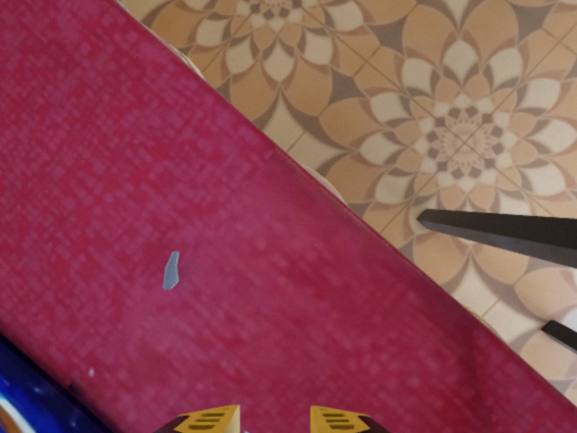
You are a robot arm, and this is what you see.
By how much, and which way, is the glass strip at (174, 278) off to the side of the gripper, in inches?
left by 2.9in
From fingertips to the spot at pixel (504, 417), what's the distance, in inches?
6.1in
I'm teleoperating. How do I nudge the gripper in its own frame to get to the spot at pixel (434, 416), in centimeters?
right by 10.4cm, down by 2.5cm, forward by 4.6cm
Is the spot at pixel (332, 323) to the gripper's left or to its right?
right
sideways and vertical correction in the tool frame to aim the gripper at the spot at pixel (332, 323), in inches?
right by 1.5in, up by 1.3in
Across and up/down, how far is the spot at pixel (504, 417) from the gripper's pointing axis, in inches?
right by 5.8in, down by 0.9in
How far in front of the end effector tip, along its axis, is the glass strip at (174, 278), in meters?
0.059m
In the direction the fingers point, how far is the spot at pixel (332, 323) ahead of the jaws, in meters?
0.052m
